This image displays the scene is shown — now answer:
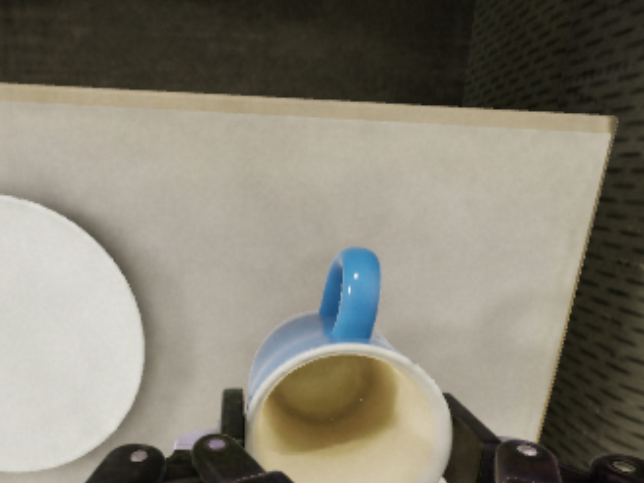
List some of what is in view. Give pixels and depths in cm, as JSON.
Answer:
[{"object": "white plate", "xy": [26, 302], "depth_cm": 20.6}]

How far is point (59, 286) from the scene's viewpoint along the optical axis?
0.684 ft

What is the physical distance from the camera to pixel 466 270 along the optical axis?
25.5 centimetres

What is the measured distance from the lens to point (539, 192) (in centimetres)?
25.9

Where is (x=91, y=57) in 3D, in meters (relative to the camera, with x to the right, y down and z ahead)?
(-0.311, -0.228, 0.613)

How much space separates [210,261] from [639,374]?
0.264 m

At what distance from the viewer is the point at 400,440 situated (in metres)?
0.164

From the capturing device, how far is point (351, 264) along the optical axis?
0.145 metres

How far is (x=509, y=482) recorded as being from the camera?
0.322 ft

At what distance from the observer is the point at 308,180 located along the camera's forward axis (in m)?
0.236

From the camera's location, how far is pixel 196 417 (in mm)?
233

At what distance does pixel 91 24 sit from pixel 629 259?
2.038 ft

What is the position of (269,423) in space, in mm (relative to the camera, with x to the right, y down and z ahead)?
(-23, 71, 172)
